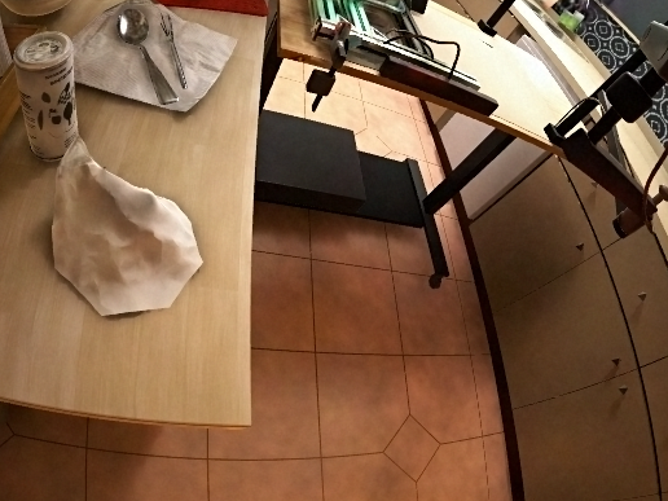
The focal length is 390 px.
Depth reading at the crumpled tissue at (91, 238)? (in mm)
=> 251 mm.
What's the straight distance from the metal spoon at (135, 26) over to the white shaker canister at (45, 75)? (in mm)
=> 250 mm.
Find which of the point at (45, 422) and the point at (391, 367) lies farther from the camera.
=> The point at (391, 367).
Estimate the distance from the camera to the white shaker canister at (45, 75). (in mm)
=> 216 mm.
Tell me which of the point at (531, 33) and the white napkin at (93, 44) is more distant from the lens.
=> The point at (531, 33).
